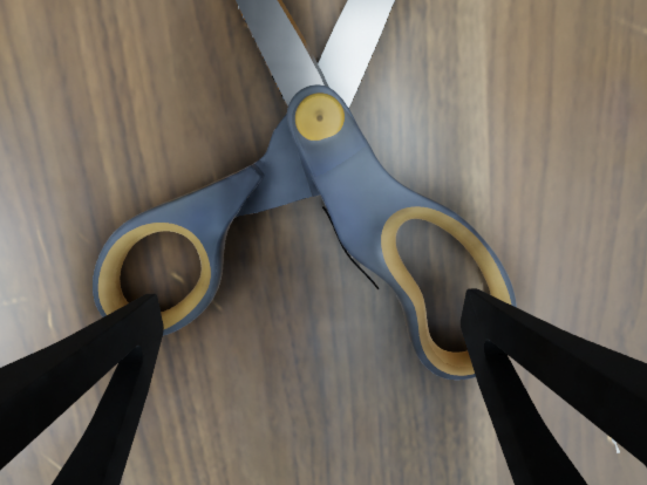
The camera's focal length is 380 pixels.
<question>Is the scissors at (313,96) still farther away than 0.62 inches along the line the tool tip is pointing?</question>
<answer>Yes</answer>
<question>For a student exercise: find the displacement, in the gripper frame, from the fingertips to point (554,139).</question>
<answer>3.4 inches to the right / 1.6 inches up / 1.5 inches forward</answer>
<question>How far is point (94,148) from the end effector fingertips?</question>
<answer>3.8 inches</answer>
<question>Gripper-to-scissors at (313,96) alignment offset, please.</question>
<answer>0.0 inches to the right / 2.2 inches up</answer>
